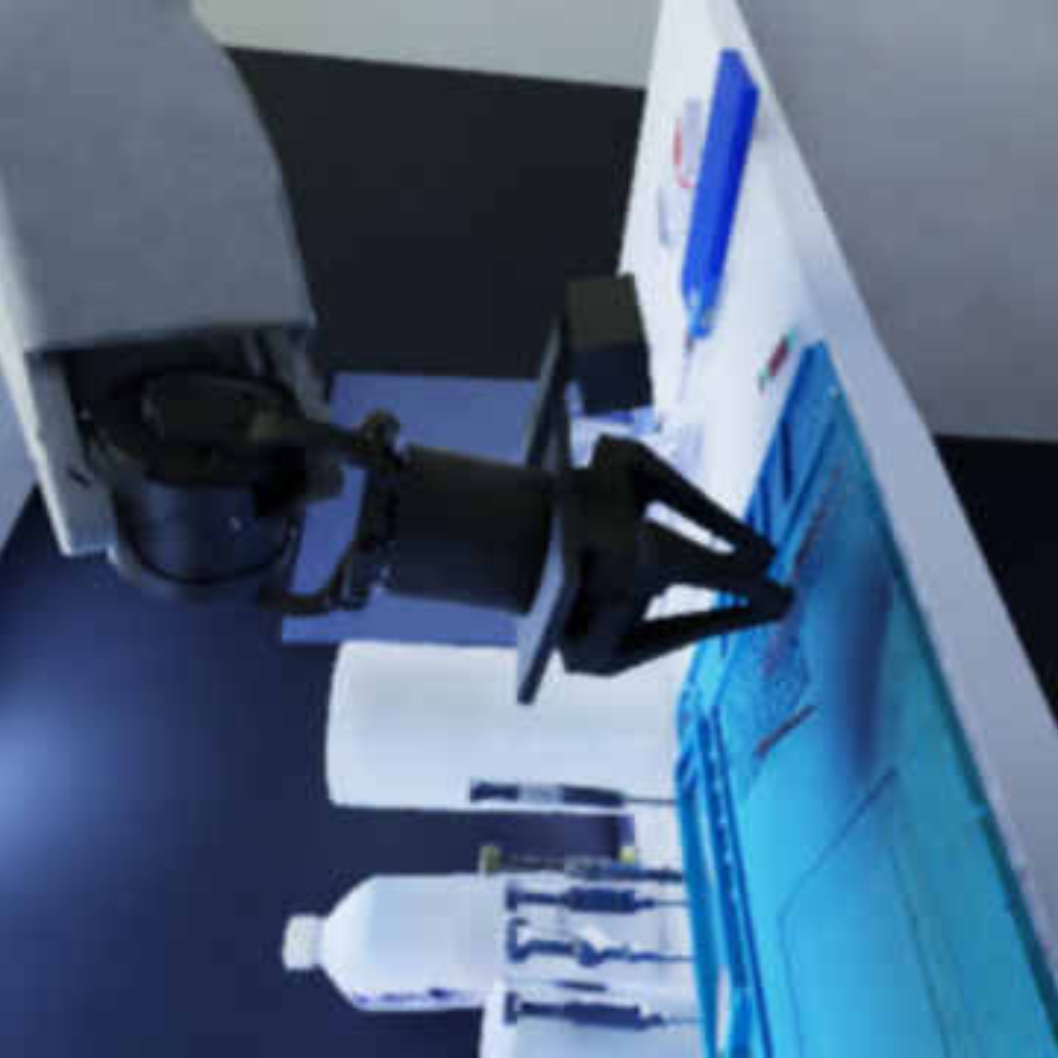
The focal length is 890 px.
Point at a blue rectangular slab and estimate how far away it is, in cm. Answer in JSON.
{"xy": [712, 239], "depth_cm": 51.9}
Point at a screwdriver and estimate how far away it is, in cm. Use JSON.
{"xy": [512, 941], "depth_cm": 48.4}
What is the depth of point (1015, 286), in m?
1.00
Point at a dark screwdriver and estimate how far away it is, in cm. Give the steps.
Position in the image: (518, 1006)
Edge pixels: (503, 1006), (678, 1017)
Size in the image = sqrt((678 - 503)^2 + (1017 - 1006)^2) = 175 px
True size: about 9.1 cm
Distance from the camera = focal length * true size / size in the image = 890 * 9.1 / 175 = 46.3 cm
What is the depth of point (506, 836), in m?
0.75
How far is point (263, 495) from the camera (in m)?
0.29
